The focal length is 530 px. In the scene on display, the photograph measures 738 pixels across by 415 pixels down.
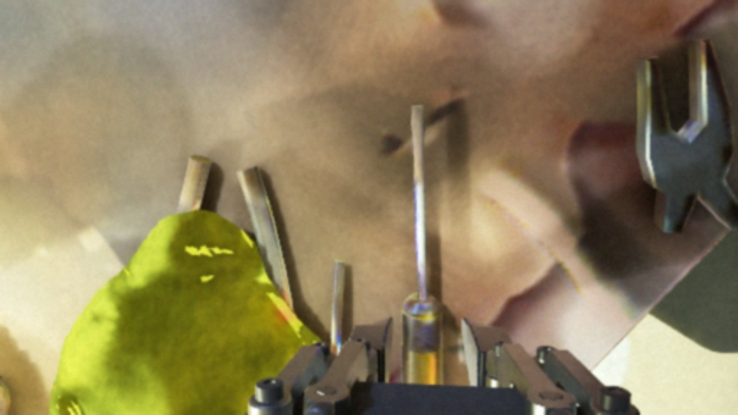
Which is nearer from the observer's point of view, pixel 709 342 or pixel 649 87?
pixel 649 87

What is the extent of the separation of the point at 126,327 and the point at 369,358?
4.68 inches

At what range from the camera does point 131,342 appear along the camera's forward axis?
225mm

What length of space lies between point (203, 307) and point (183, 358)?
0.074 ft

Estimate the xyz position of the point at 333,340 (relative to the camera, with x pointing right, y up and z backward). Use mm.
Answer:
(-17, -63, -252)

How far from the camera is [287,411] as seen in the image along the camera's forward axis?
12.1 cm

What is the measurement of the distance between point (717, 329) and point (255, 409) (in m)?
0.821

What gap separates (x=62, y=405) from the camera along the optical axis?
0.768 ft

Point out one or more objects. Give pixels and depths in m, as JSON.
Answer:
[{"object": "pliers", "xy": [668, 169], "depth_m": 0.196}, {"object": "thin rod", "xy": [339, 275], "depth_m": 0.245}, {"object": "yellow screwdriver", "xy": [424, 352], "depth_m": 0.234}]

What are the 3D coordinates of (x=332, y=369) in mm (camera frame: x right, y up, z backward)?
(-10, -42, -140)

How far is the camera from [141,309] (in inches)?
9.00

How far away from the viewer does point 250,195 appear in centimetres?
23.7

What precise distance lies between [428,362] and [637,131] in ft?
0.419

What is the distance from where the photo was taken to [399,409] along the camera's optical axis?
0.426 ft

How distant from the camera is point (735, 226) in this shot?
198mm

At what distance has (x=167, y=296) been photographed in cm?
22.7

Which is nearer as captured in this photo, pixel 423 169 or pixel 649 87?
pixel 649 87

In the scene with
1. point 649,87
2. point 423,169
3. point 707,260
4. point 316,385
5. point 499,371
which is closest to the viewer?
point 316,385
